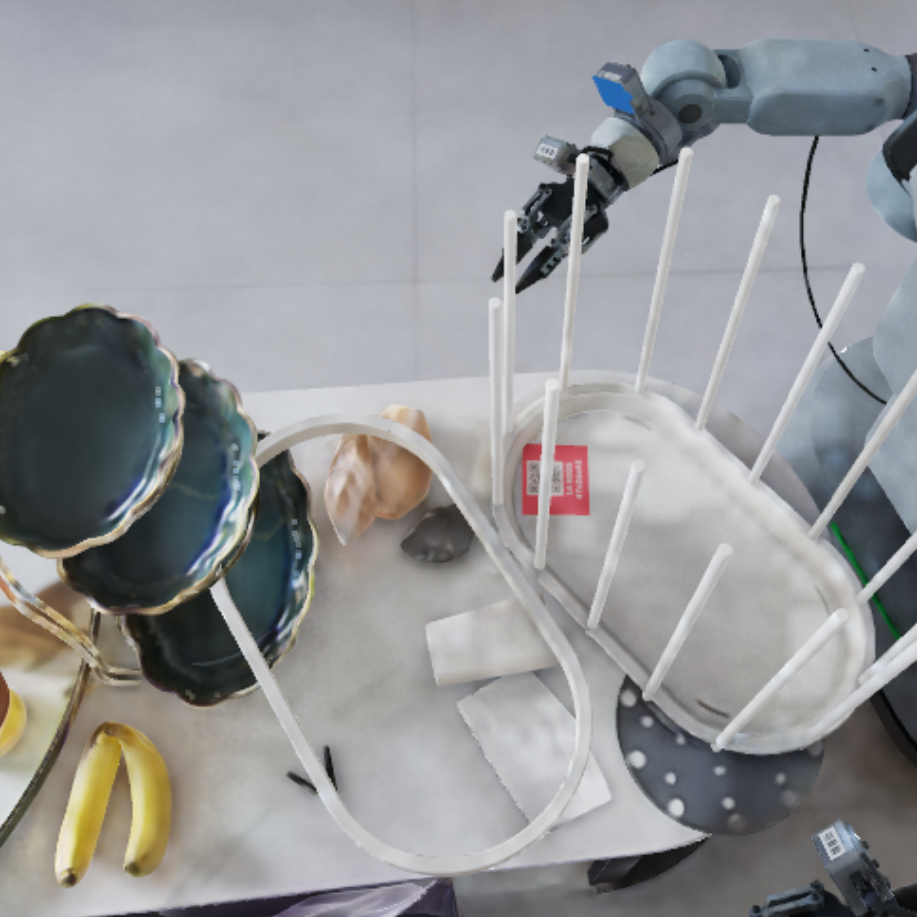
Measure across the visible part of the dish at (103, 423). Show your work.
Real span ≈ 19.2 cm
Edge pixels: (23, 547), (126, 312)
Span in the image = √((126 − 23)² + (547 − 312)²) = 257 px
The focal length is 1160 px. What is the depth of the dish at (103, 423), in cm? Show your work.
Depth = focal length × real span / span in the image = 1160 × 19.2 / 257 = 86.7 cm
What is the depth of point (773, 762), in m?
1.089
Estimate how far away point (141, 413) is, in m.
0.879
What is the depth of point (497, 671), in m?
1.080
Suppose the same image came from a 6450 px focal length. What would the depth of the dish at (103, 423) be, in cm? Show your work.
Depth = focal length × real span / span in the image = 6450 × 19.2 / 257 = 481.9 cm
